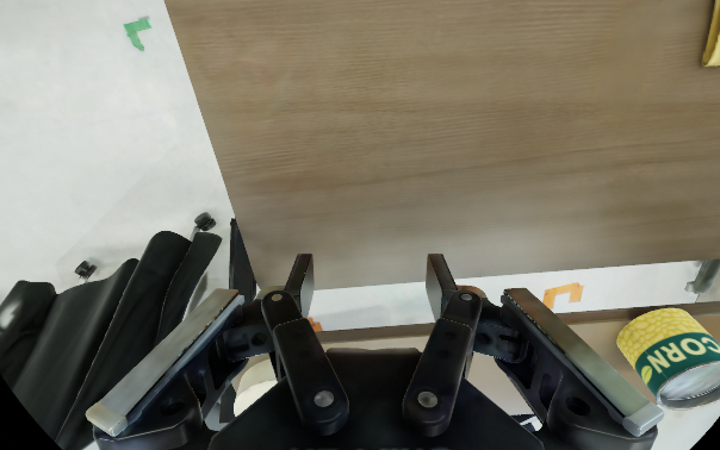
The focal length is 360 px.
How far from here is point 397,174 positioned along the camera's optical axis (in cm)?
37.9

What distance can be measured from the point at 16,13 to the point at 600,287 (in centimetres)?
203.5

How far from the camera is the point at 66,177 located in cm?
115.6

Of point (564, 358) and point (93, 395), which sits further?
point (93, 395)

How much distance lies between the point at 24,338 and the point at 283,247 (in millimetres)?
956

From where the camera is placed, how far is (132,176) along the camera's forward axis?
115.5cm

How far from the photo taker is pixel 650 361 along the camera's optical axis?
0.293 m

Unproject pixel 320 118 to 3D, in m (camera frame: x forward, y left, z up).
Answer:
(0.346, 0.038, 0.102)

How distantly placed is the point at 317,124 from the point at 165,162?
0.966 m

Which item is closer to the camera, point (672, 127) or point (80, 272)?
point (672, 127)

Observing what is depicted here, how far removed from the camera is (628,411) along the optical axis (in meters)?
0.086

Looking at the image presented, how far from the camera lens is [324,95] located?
33.5cm

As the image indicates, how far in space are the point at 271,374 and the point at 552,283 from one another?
4.533 feet

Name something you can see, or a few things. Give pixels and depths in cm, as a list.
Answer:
- corn can (675,360): 27.8 cm

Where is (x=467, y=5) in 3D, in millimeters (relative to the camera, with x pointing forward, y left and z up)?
(298, -89, 181)

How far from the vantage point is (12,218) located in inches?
48.70

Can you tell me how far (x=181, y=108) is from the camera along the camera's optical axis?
1.040m

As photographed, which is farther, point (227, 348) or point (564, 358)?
point (227, 348)
